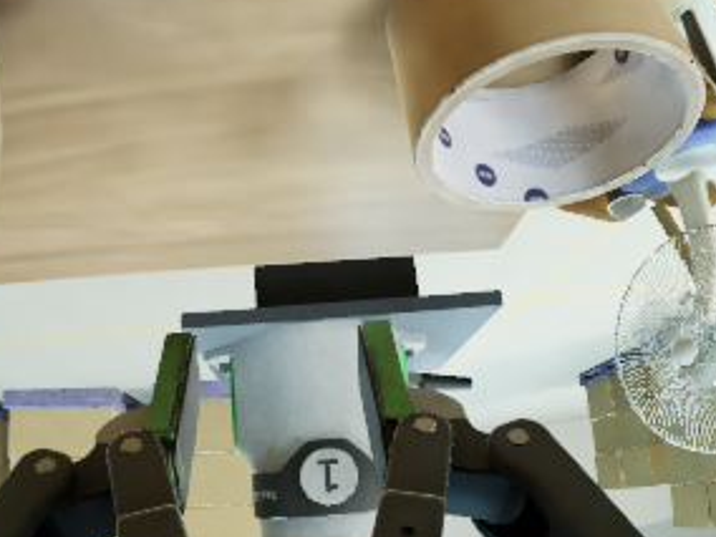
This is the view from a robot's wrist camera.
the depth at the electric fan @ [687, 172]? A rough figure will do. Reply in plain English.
It's 92 centimeters away.

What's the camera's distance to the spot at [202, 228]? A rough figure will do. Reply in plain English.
The spot at [202, 228] sits about 29 centimeters away.

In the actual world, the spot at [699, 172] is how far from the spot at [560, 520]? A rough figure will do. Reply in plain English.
About 102 centimeters apart.

